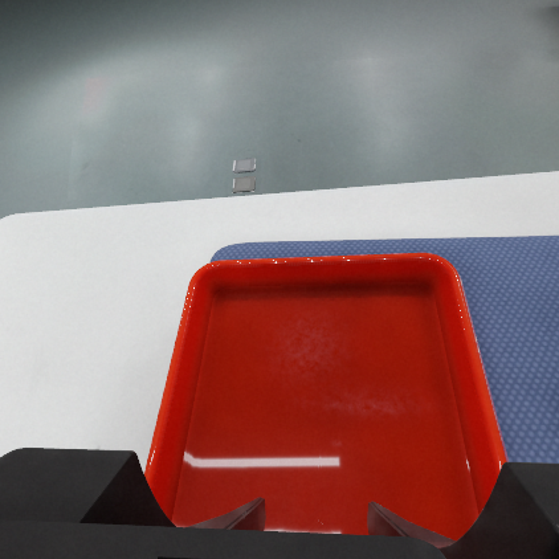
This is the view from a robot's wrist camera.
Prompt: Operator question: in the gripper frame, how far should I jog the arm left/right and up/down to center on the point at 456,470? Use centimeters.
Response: 10 right, then 7 down

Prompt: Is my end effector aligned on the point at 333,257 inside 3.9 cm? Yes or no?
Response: No.

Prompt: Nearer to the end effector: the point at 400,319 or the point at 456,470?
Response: point at 456,470

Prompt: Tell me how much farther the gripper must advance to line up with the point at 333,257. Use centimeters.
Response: 21

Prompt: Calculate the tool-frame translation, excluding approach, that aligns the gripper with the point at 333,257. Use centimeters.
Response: 1 right, then 6 up

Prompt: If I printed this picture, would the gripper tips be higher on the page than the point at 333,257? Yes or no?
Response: No.

